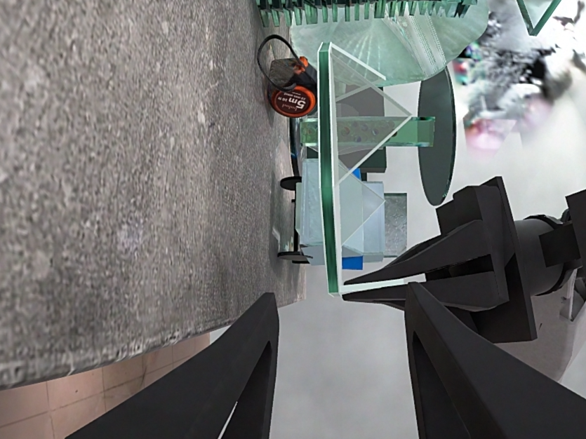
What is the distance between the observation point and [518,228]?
0.694 ft

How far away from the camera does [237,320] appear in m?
0.09

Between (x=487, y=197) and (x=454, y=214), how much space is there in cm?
4.7

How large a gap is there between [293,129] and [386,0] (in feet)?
0.96

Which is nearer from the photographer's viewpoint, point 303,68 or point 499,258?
point 499,258

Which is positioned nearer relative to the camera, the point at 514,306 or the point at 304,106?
the point at 514,306

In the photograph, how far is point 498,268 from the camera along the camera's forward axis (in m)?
0.19

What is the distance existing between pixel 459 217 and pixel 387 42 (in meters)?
0.41

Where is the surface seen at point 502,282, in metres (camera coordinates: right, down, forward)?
(0.115, 0.037, 0.184)

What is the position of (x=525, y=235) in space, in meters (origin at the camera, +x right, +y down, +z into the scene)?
(0.147, 0.013, 0.206)

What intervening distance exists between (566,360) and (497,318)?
0.14 m

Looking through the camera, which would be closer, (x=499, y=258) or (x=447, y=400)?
(x=447, y=400)

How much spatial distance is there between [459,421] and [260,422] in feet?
0.17

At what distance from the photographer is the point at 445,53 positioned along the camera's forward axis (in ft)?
1.59

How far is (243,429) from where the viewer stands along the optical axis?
9.0 centimetres

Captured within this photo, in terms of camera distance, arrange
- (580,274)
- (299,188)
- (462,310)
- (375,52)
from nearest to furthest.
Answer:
(462,310) → (580,274) → (299,188) → (375,52)

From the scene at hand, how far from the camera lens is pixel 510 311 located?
0.19m

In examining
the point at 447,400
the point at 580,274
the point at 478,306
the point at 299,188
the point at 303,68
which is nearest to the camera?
the point at 447,400

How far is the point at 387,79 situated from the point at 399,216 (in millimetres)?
217

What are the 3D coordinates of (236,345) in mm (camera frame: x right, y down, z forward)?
(-13, 27, 78)

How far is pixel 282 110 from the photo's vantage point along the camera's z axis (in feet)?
1.42

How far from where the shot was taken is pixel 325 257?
158 mm

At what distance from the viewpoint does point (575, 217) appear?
141 mm
